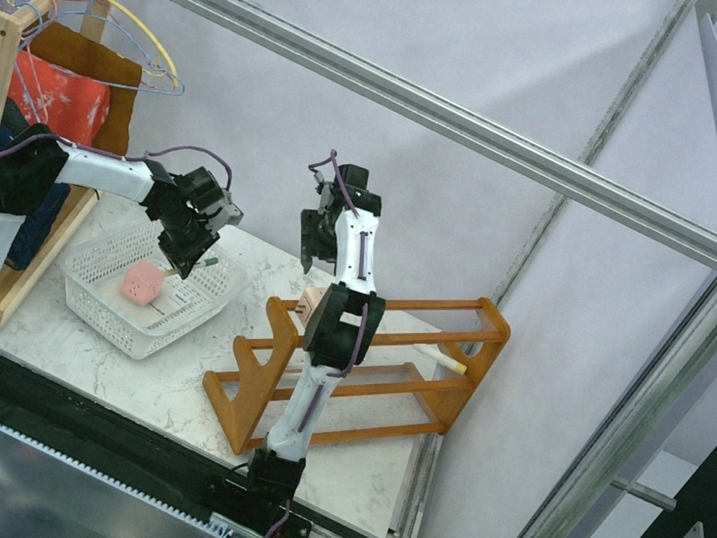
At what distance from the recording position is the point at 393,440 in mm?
2046

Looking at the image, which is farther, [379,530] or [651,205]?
[379,530]

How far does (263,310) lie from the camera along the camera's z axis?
2.210 metres

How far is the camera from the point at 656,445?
1212 millimetres

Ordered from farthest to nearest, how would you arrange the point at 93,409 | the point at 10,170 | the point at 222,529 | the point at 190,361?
the point at 190,361
the point at 93,409
the point at 222,529
the point at 10,170

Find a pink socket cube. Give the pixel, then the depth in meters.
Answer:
(145, 282), 2.017 meters

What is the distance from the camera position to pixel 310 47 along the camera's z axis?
3.400ft

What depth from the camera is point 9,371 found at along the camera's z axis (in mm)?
1800

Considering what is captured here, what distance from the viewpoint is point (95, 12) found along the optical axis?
2058 millimetres

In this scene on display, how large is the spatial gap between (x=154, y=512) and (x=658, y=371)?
2.963 feet

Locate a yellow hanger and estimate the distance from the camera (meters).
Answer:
(168, 60), 1.986 meters

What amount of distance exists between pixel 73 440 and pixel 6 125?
22.58 inches

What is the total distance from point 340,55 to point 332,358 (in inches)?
25.94

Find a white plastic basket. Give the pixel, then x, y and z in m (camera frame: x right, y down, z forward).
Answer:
(187, 323), at (-0.323, 0.103, 1.916)

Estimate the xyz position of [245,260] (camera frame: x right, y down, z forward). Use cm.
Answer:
(-26.1, -2.0, 233.0)

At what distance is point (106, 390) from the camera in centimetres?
184.1

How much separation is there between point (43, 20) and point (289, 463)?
1010 mm

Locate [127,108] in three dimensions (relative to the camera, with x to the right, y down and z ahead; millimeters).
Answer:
(-466, -324, 2036)

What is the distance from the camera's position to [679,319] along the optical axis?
1326 mm

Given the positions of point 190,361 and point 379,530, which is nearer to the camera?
point 379,530
